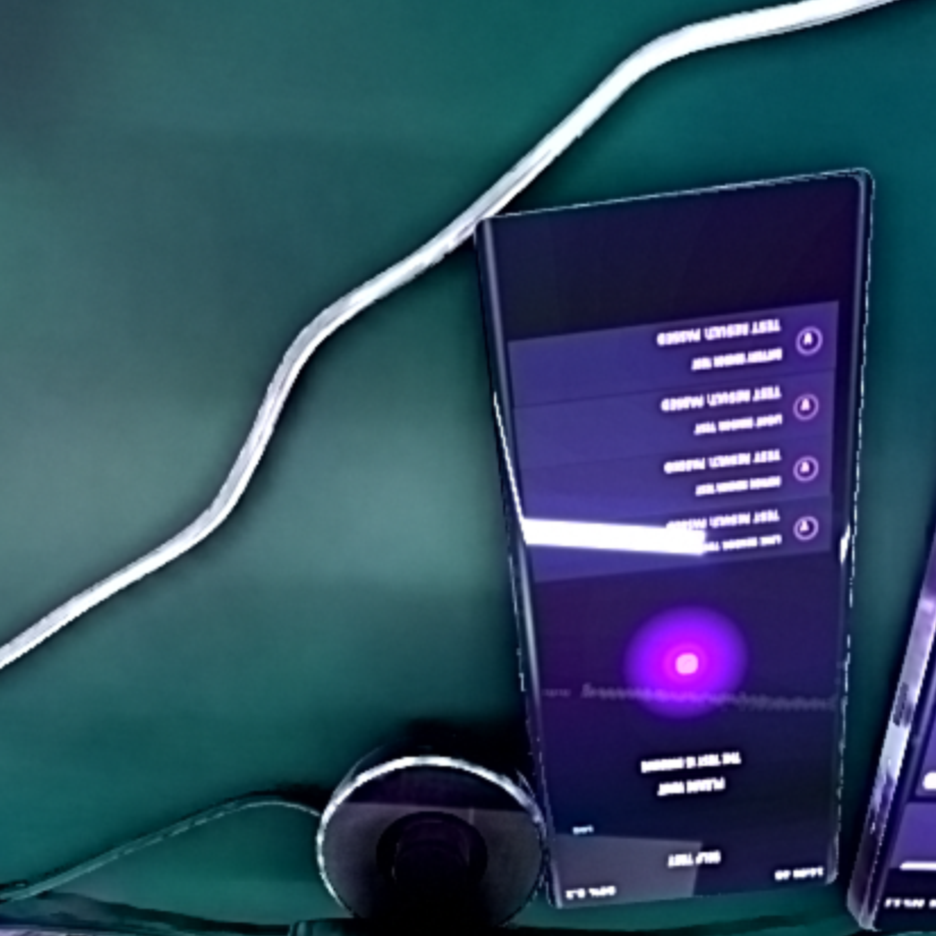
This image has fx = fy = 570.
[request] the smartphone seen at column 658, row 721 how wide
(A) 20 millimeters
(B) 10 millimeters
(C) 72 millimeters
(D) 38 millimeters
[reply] (C) 72 millimeters
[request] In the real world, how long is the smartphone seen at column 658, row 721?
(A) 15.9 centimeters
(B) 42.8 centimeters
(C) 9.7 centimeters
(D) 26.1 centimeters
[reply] (A) 15.9 centimeters
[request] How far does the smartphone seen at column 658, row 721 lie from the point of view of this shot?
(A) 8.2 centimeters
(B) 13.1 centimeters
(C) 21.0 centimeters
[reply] (B) 13.1 centimeters
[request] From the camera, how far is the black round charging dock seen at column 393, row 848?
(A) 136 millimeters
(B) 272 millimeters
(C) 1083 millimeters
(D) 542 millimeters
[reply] (A) 136 millimeters
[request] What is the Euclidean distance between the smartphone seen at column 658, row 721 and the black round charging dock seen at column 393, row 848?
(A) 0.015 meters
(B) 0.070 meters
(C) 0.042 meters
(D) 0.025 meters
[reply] (B) 0.070 meters
